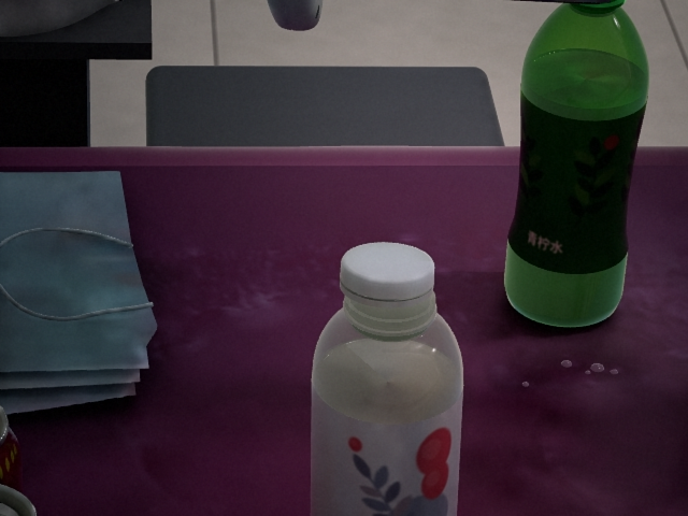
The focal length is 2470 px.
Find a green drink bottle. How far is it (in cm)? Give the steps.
Pixel: (560, 79)
Edges: (519, 157), (634, 167)
Size in the image = sqrt((634 - 519)^2 + (167 - 157)^2) = 115 px
Real size ≈ 5.9 cm
Distance from the camera = focal length * real size / size in the image = 2470 * 5.9 / 115 = 126.7 cm
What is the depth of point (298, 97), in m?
2.107
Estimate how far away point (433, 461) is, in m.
1.056
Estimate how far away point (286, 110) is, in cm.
208.7
